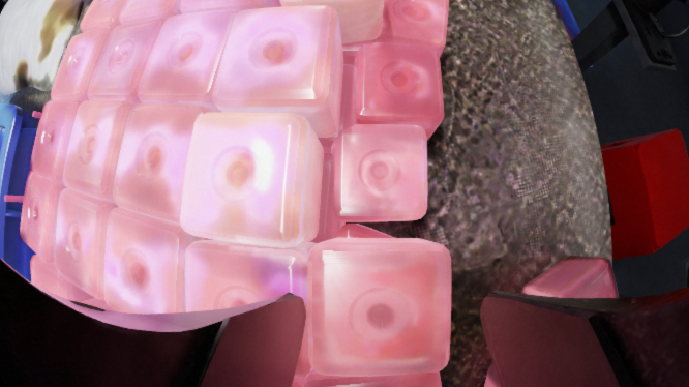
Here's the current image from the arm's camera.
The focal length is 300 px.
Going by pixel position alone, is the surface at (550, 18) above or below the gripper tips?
above
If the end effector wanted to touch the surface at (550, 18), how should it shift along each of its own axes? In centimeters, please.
right by 18.6, up by 11.9, forward by 23.4
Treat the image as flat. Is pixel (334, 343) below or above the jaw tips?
below
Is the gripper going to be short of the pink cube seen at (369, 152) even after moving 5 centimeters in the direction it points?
yes
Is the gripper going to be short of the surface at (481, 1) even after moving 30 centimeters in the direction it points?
no
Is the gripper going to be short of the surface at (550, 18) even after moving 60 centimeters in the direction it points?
no
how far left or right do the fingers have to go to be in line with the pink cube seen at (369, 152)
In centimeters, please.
left by 0.9
